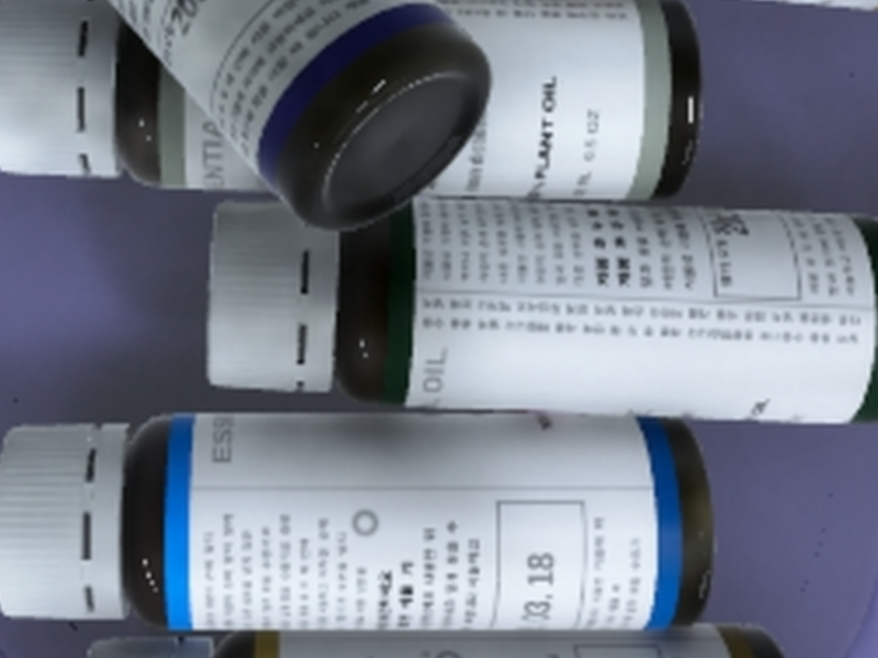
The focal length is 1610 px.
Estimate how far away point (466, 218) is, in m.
0.179
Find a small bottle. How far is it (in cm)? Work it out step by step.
Position in the image: (561, 509)
Edges: (123, 521), (712, 521)
Size in pixels = 712 - 123 = 589 px
Physical size ≈ 6.3 cm
Depth = focal length * physical size / size in pixels = 1610 * 6.3 / 589 = 17.2 cm
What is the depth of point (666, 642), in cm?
18.0
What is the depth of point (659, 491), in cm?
17.4
